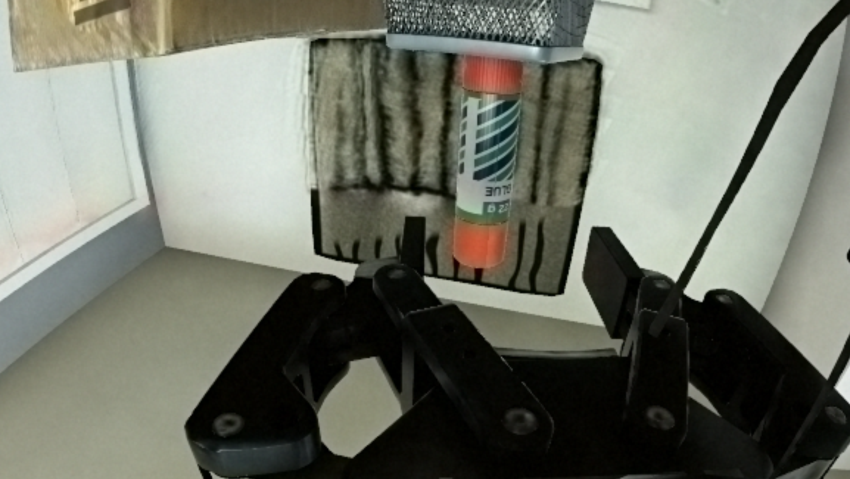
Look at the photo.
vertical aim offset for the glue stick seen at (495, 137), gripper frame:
0.026m up
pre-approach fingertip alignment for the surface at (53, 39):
0.266m to the left / 0.093m up
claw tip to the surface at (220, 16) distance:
0.179m
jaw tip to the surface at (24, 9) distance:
0.364m
